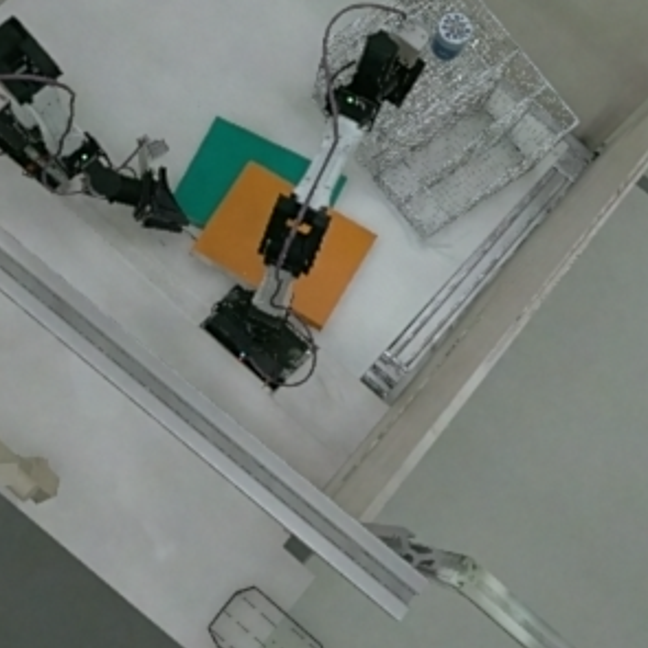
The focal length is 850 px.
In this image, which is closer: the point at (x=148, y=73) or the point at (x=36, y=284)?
point at (x=36, y=284)
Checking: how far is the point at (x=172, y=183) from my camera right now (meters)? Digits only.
1.8
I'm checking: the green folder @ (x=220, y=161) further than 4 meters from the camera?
No.
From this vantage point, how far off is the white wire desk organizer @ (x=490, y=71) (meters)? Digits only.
1.6
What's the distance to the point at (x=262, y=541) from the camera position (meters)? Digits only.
1.6
